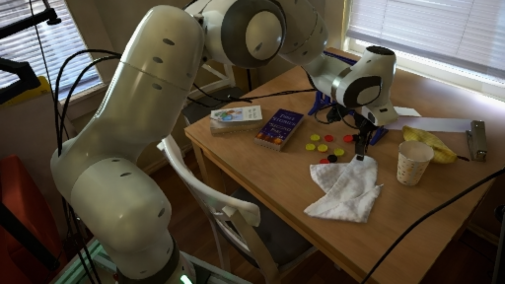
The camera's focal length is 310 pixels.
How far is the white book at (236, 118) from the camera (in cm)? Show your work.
True size ≈ 19.9 cm
Endpoints: (210, 122), (262, 116)
Size in the image = √((262 - 210)² + (122 - 116)²) = 52 px
Distance = focal length × true size / size in the image = 310 × 19.9 / 52 = 118.6 cm
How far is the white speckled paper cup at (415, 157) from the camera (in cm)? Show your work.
True size ≈ 12.7 cm
Endpoints: (414, 185), (417, 141)
Size in the image = √((417 - 414)² + (185 - 141)²) = 44 px
Distance = focal length × true size / size in the image = 310 × 12.7 / 44 = 89.5 cm
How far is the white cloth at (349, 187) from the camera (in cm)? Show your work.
True size ≈ 18.0 cm
Endpoints: (316, 183), (380, 192)
Size in the image = √((380 - 316)² + (192 - 183)²) = 65 px
Distance = focal length × true size / size in the image = 310 × 18.0 / 65 = 85.8 cm
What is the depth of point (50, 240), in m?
1.226
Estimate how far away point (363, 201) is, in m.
0.872
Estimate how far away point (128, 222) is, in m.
0.405
